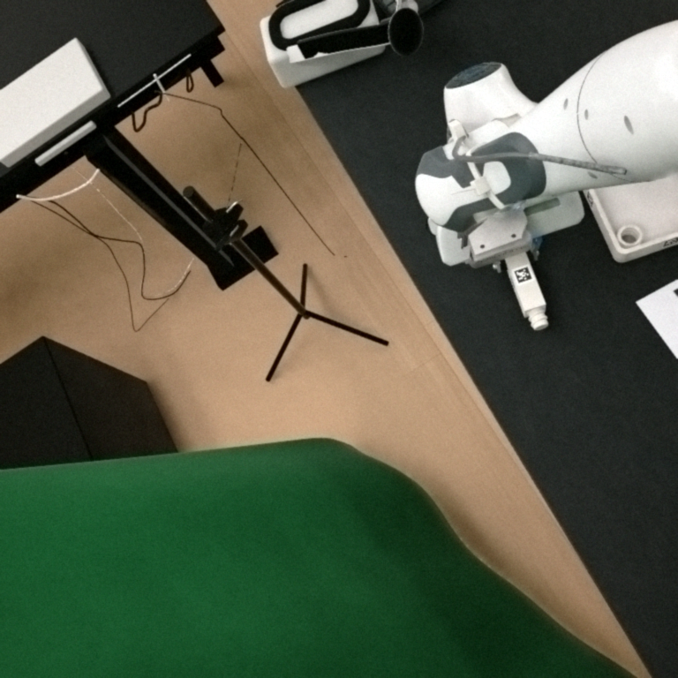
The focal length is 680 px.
From the lens, the headset at (290, 31) is about 1.152 meters away.
Comparing how far the surface at (549, 524) and the white desk leg at (517, 265) are from the camera, the farther is the surface at (549, 524).
The image puts the surface at (668, 103) at a depth of 0.439 meters.
In this image, the depth of the surface at (61, 350) is roughly 1.590 meters.
The distance from the camera to the surface at (614, 7) comes out to 1.100 meters.
